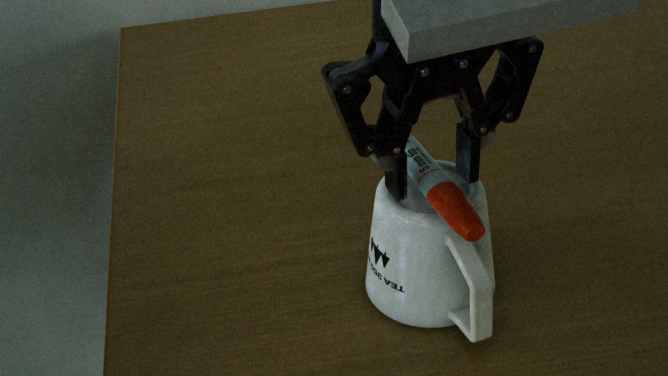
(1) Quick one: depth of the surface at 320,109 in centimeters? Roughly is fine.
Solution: 90
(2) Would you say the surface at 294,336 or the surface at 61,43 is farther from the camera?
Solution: surface at 61,43
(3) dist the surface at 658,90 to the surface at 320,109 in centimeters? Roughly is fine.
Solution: 32
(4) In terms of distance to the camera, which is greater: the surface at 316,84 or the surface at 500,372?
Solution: surface at 316,84
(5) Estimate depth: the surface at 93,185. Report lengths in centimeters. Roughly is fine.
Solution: 121
